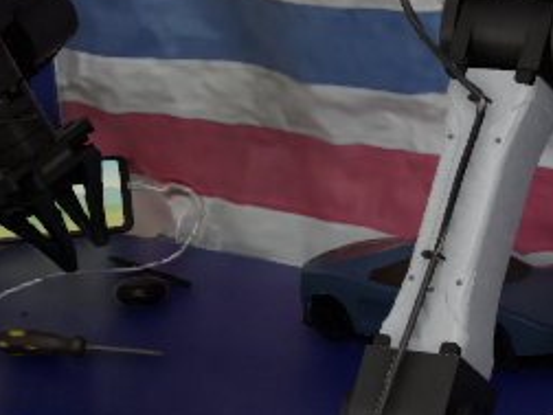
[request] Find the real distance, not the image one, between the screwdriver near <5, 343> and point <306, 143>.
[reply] 0.36 m
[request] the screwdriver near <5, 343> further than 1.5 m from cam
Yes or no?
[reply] yes
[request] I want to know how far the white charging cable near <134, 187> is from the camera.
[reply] 2.78 m
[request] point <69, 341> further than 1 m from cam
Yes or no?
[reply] yes
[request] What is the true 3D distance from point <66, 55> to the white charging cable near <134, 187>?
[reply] 0.14 m
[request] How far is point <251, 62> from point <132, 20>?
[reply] 0.13 m
